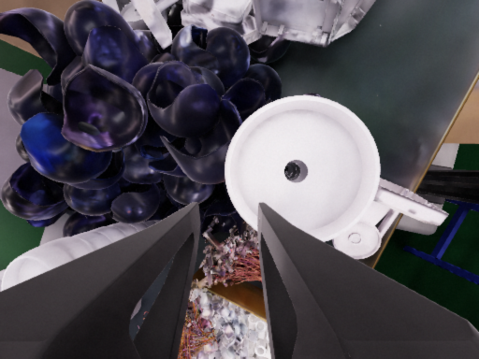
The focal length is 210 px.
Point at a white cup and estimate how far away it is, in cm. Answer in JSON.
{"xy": [335, 194], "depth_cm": 14.3}
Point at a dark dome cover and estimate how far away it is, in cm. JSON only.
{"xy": [96, 99], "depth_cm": 30.6}
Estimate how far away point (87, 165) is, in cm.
29.2
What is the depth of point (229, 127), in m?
0.294
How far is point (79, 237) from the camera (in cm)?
32.6
